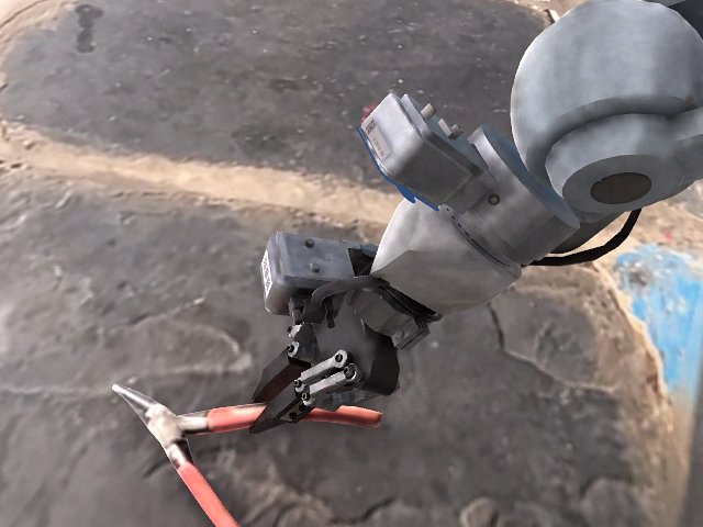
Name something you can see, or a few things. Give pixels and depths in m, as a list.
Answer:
- pliers (191, 423): 0.427 m

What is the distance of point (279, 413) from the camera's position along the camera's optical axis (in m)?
0.412

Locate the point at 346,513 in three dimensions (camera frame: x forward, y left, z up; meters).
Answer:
(0.437, 0.003, -0.171)

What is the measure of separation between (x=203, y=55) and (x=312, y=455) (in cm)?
57.7

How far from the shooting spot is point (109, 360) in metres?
0.499

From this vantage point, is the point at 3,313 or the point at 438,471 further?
the point at 3,313

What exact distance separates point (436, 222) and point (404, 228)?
0.016 meters

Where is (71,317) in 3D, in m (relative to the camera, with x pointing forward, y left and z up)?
(0.523, 0.229, -0.045)

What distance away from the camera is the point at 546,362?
1.794 ft

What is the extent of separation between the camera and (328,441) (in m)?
0.473

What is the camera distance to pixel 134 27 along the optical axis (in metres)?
0.862

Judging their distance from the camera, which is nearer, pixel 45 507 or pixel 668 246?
pixel 45 507

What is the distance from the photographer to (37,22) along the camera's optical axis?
844mm

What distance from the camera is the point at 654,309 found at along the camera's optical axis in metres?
0.606

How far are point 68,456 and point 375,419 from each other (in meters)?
0.214

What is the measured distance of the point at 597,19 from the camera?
286 mm

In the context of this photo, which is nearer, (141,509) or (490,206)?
(490,206)

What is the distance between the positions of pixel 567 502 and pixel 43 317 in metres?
0.430
